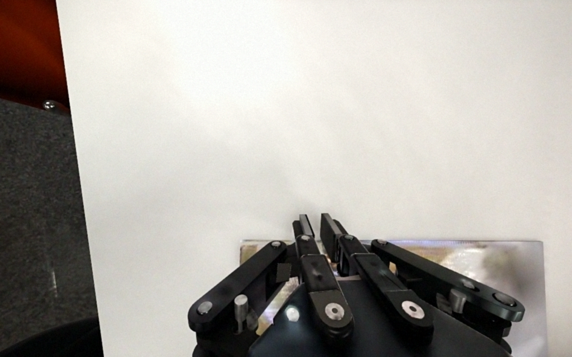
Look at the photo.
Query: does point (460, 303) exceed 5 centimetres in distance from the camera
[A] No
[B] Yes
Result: B
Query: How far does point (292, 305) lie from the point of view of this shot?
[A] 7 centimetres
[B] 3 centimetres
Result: A
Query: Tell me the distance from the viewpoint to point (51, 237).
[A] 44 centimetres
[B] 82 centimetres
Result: B
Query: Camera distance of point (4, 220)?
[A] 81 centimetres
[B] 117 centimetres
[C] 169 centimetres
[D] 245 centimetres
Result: A
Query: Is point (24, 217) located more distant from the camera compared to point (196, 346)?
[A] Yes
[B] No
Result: A
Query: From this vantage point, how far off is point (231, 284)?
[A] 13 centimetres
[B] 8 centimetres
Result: B
